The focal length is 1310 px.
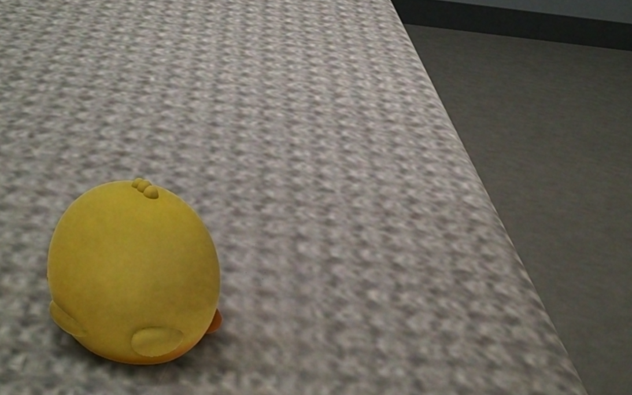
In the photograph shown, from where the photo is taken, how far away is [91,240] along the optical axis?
0.810 ft

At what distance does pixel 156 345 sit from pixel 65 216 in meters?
0.032

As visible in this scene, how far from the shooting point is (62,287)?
0.251 metres

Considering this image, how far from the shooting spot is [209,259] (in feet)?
0.835

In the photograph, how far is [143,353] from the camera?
249mm

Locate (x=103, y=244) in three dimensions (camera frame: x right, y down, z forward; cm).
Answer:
(-4.0, 0.9, 24.6)

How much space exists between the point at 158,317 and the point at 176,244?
14 millimetres

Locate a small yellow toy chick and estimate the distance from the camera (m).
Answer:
[135,277], 0.245 m

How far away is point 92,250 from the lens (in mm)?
246

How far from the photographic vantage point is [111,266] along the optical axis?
24.5 cm

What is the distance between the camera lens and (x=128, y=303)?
0.245 metres

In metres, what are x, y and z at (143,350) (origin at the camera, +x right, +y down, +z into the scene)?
(-0.033, 0.029, 0.248)

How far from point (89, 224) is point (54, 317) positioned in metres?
0.021

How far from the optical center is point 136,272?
0.245 meters
